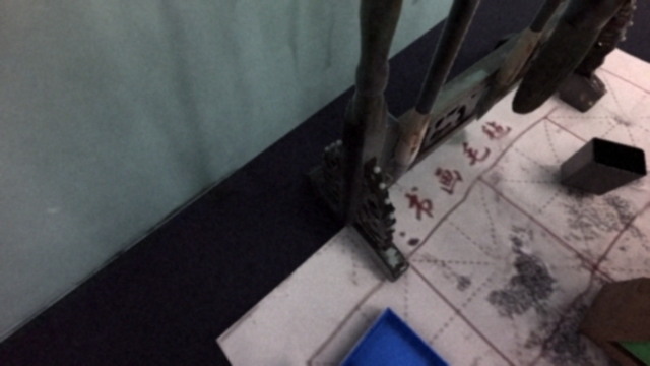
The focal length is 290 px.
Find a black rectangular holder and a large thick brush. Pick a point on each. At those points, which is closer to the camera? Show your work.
Black rectangular holder: pixel (608, 160), depth: about 23.4 cm
Large thick brush: pixel (530, 93), depth: about 20.4 cm
Compare the depths: 20.4 < 23.4
Answer: large thick brush
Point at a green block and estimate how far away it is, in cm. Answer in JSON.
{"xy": [636, 350], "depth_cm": 17.5}
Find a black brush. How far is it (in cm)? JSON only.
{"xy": [410, 133], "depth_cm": 14.3}
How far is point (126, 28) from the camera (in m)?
0.152
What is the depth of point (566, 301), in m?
0.212
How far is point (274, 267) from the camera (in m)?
0.236
